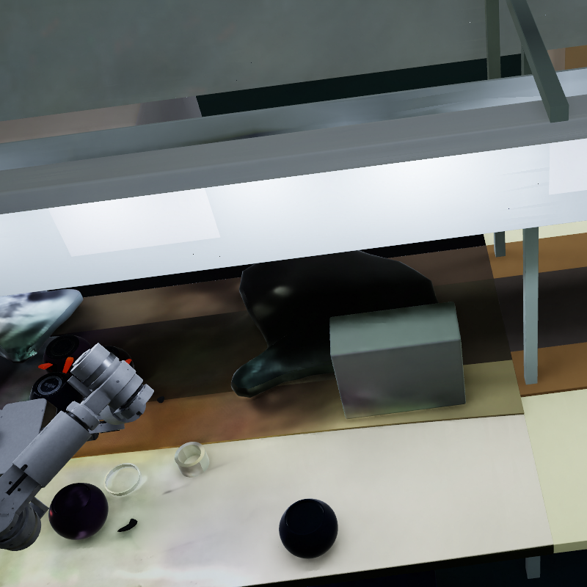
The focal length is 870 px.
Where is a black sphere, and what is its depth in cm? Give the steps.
Location: (318, 520)
Edges: (287, 550), (330, 507)
Apparent span = √((330 - 287)² + (550 - 507)²) = 61 px
Actual span ≈ 13.1 cm
Distance from the camera = focal length × actual span / apparent span = 870 × 13.1 / 61 = 186.8 cm
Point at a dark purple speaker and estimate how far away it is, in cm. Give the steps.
Location: (84, 511)
Edges: (78, 482), (78, 539)
Apparent span = 539 - 482 = 57 px
Actual span ≈ 13.0 cm
Distance from the camera = focal length × actual span / apparent span = 870 × 13.0 / 57 = 198.4 cm
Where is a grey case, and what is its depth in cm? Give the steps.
Location: (412, 379)
Edges: (334, 368), (462, 352)
Apparent span = √((462 - 334)² + (368 - 352)²) = 129 px
Actual span ≈ 30.8 cm
Distance from the camera = focal length × actual span / apparent span = 870 × 30.8 / 129 = 207.7 cm
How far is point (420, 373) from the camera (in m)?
2.125
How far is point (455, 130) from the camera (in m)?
1.431
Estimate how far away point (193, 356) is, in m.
2.440
